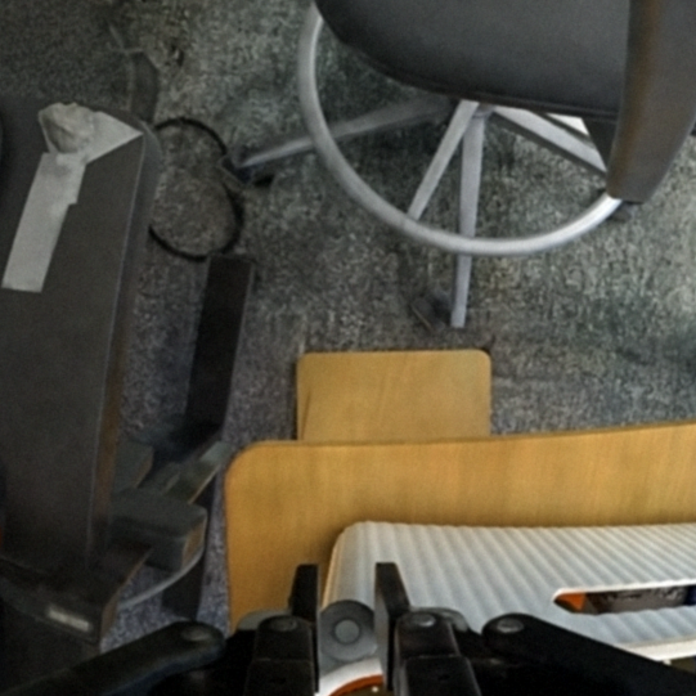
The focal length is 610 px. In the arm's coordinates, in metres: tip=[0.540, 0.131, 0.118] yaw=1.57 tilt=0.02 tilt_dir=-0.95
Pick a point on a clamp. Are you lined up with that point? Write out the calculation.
Clamp: at (144, 525)
Going straight down, the gripper lands at: (341, 466)
Offset right in the image ≈ -0.098 m
Offset up in the image ≈ -0.023 m
Image right, in the arm's axes = (cos(yaw), sin(yaw)) = (cos(1.57), sin(1.57)) = (0.001, 1.000)
Image up, in the arm's axes = (-sin(yaw), cos(yaw)) = (-1.000, 0.001)
Move = offset right × image right + offset up × image up = -0.098 × (0.001, 1.000) + (-0.023) × (-1.000, 0.001) = (0.023, -0.098) m
Target = tip + move = (0.540, 0.131) + (0.023, -0.098) = (0.563, 0.033) m
Length of the move = √(0.023² + (-0.098)²) = 0.101 m
Lined up (within 0.02 m)? 0.101 ≥ 0.02, so no
